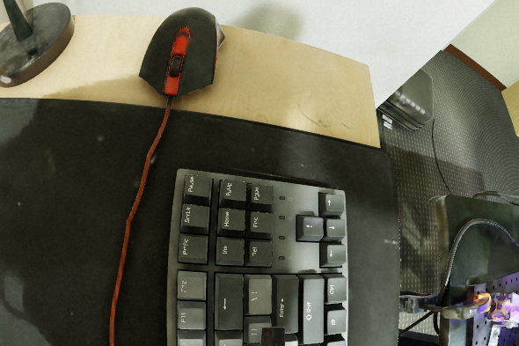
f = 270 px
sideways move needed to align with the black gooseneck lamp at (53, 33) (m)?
Left 0.23 meters.

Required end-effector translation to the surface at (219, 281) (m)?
Left 0.03 meters, up 0.02 meters, forward 0.03 meters.

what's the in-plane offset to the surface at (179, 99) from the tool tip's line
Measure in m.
Left 0.09 meters, up 0.13 meters.

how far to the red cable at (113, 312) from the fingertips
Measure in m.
Approx. 0.11 meters.

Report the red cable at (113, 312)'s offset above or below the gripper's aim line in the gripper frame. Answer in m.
Down 0.01 meters.

